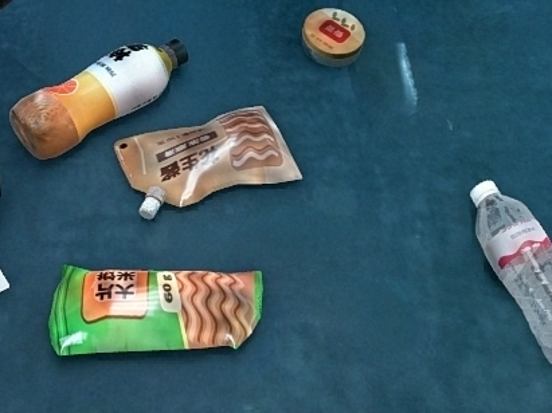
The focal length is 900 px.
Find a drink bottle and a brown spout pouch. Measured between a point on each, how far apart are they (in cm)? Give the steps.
Drink bottle: pixel (132, 79), depth ≈ 97.1 cm
Brown spout pouch: pixel (241, 148), depth ≈ 98.7 cm
Offset across the image ≈ 13.5 cm
Depth offset = 98.7 - 97.1 = 1.6 cm
Total distance = √(offset across the image² + depth offset²) = √(13.5² + 1.6²) = 13.6 cm
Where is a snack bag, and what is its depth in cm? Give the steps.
Location: (129, 321)
Edges: (51, 309), (260, 316)
Size in pixels = √((260 - 51)² + (316 - 309)²) = 209 px
Actual size ≈ 19.8 cm
Depth = focal length · actual size / size in pixels = 900 · 19.8 / 209 = 85.3 cm
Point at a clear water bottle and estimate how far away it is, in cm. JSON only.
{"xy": [509, 254], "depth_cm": 95.5}
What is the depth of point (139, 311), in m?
0.853
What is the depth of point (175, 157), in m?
0.974
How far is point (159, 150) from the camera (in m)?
0.981
